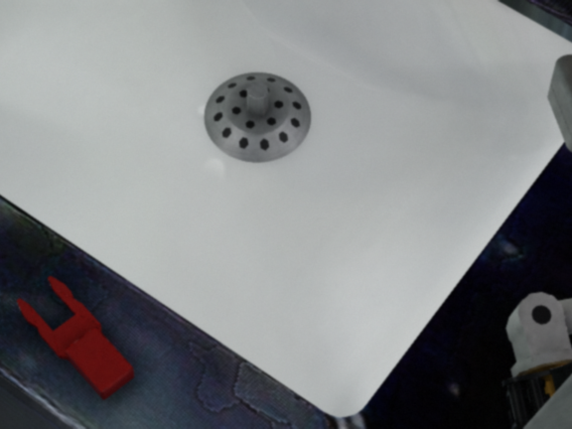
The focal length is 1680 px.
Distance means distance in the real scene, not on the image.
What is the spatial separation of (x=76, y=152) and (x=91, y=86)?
0.05 m

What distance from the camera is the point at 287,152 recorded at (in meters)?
1.17

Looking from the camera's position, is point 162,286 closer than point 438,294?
No

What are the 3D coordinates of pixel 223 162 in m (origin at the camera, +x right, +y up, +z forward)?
(-0.043, 0.036, 1.164)

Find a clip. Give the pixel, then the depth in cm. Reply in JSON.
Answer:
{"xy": [91, 357], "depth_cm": 90.5}

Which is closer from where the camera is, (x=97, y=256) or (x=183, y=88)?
(x=97, y=256)

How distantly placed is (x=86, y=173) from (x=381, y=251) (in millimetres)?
213

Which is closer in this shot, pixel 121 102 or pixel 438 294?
pixel 438 294

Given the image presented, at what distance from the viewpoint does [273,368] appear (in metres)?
1.06

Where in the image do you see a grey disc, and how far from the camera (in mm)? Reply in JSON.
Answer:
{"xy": [273, 124], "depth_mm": 1165}

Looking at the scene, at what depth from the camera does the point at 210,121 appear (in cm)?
117.6

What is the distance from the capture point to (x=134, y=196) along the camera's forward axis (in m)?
1.15

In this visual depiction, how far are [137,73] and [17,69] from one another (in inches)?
3.37

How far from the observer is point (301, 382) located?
1.05 m

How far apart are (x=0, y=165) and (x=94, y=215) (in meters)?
0.07

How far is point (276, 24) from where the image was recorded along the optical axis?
3.967 feet

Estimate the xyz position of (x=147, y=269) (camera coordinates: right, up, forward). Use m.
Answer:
(-0.092, -0.037, 1.115)

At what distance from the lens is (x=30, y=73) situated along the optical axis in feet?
3.82

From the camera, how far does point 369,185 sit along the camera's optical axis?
114.4 cm
